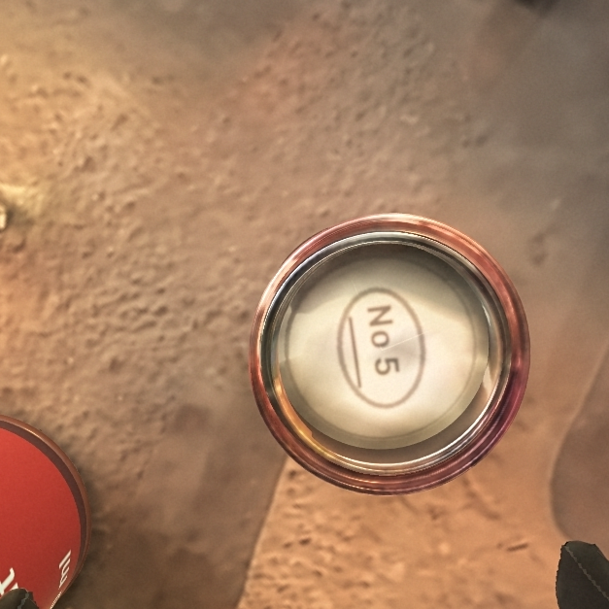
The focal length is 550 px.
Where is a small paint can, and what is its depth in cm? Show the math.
Pixel: (387, 341)
Opposite edges: (389, 212), (389, 496)
Span in the image = 496 − 212 = 284 px
Physical span ≈ 8.2 cm
Distance = focal length × physical span / span in the image = 550 × 8.2 / 284 = 15.9 cm
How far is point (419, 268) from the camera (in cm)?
15.6
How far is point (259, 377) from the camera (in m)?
0.156
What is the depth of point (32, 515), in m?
0.187
